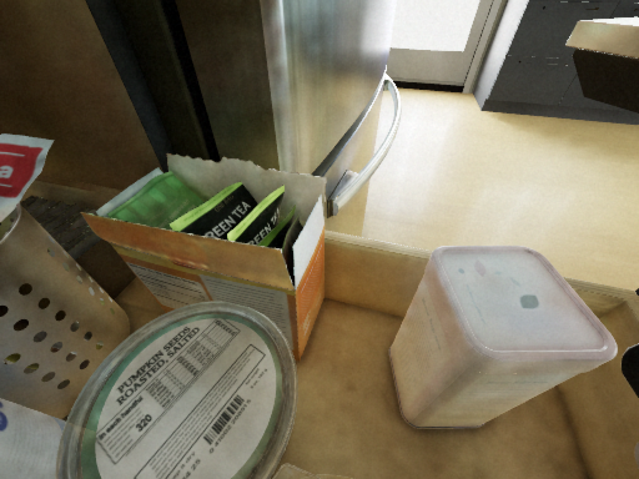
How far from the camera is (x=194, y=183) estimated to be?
0.218 meters

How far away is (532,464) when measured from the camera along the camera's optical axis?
180mm

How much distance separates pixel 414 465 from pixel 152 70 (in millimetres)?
349

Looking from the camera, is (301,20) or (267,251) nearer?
(267,251)

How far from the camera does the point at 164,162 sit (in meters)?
0.245

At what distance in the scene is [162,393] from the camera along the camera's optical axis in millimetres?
148

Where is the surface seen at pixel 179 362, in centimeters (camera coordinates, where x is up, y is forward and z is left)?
(-7.6, 16.1, 8.6)

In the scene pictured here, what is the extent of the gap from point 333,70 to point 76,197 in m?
0.303

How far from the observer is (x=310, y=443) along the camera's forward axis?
0.617 ft

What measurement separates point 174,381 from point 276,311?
0.230ft

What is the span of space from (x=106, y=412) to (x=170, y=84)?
0.745 ft

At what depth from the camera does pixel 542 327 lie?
0.383 ft

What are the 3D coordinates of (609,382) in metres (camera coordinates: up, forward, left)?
(-0.096, 0.176, -0.195)

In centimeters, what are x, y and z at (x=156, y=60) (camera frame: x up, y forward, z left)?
(13.6, 19.9, 12.3)

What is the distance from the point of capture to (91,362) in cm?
20.0

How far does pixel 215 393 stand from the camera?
14.9 centimetres

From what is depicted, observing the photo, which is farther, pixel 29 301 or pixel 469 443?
pixel 469 443

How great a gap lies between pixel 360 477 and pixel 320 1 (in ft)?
1.112

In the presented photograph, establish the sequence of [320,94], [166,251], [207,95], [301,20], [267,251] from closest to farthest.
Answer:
[267,251], [166,251], [301,20], [207,95], [320,94]

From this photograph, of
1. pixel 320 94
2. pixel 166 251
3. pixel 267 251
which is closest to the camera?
pixel 267 251

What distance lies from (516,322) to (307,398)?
160 millimetres

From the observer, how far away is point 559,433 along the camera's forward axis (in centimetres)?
19.3
